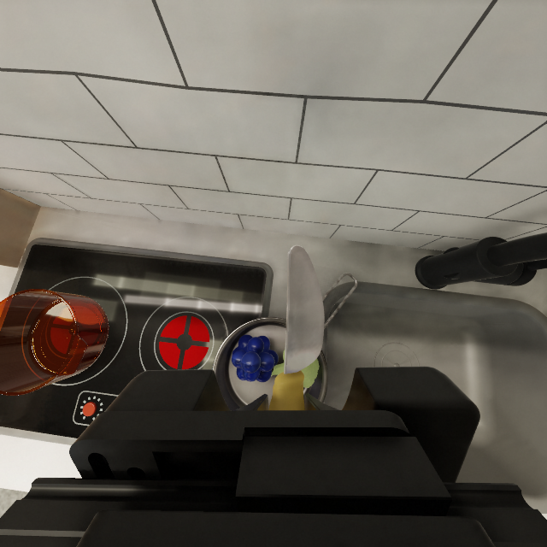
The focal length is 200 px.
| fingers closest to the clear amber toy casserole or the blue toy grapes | The blue toy grapes |
